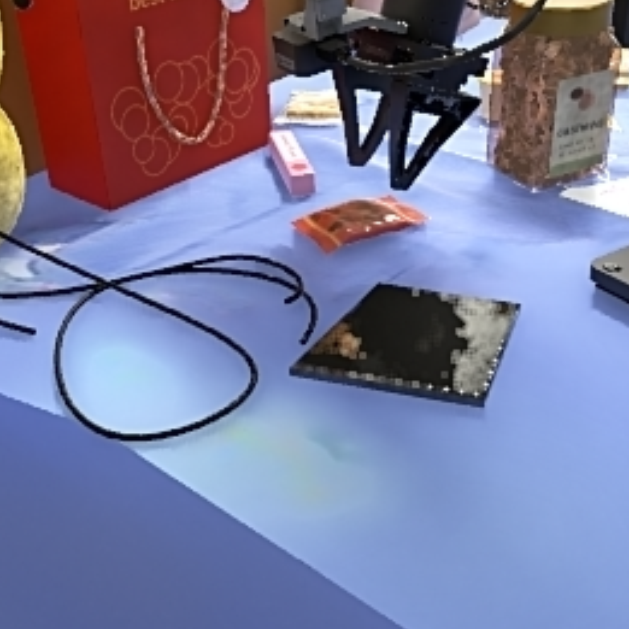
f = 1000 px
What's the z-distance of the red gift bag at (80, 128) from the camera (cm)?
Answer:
80.9
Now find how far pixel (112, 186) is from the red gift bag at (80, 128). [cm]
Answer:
5.1
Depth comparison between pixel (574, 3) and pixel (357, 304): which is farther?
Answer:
pixel (574, 3)
